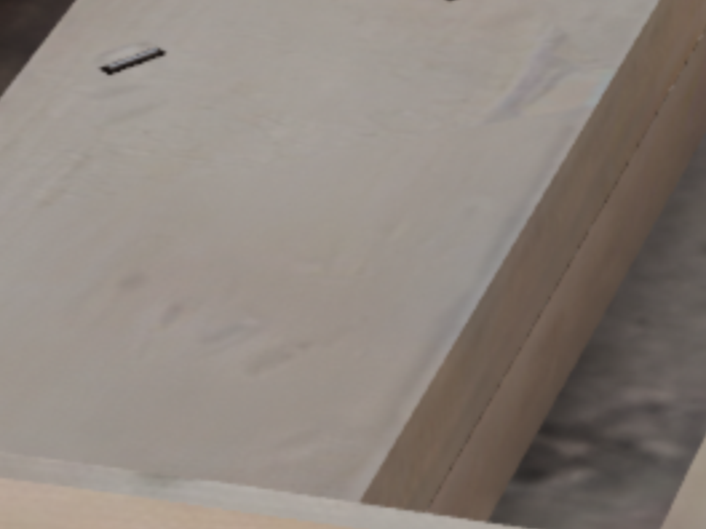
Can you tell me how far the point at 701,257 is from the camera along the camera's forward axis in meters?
0.933

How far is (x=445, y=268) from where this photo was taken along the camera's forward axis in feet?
2.804

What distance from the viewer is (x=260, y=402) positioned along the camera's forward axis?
0.824m

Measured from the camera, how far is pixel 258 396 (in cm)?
82.5

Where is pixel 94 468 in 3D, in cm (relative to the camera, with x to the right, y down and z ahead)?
(-2.9, 2.3, 76.1)

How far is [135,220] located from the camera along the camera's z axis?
2.840 ft

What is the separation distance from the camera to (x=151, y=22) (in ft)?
3.007

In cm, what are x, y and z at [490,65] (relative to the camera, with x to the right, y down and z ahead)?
(1.8, -2.6, 90.6)

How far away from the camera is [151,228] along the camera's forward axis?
0.864 m

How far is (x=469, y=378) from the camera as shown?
0.848 metres

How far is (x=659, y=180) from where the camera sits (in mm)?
940

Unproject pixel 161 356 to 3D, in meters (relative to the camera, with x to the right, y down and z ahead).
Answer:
(-0.023, 0.011, 0.834)
